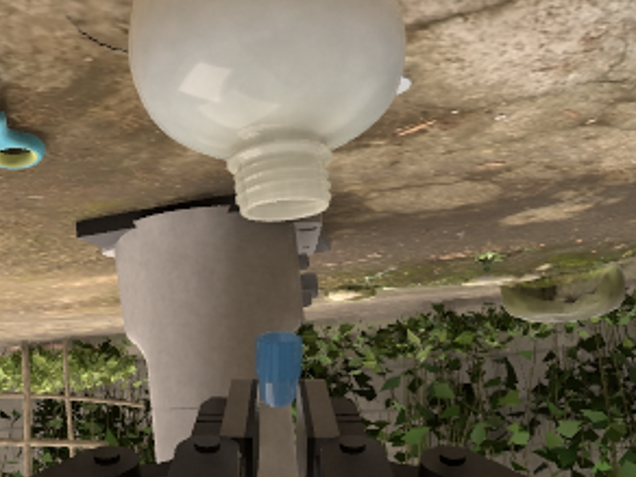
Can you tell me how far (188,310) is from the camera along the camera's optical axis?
0.441 m

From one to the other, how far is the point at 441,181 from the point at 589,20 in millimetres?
240

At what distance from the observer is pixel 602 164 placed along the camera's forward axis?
18.23 inches

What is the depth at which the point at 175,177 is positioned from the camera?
40.2 cm

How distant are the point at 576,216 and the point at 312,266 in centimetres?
33.5

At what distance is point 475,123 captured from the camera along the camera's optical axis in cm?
36.2

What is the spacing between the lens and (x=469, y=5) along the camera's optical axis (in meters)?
0.233

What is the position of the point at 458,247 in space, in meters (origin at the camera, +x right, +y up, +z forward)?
(0.174, -0.009, 0.780)

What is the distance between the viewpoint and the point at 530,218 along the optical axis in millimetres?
647

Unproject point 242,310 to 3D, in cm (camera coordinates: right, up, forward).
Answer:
(-5.3, -5.1, 44.8)

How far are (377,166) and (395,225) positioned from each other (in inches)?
7.77

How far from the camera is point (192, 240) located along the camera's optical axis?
0.443 meters

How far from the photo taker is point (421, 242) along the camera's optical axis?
72.6cm
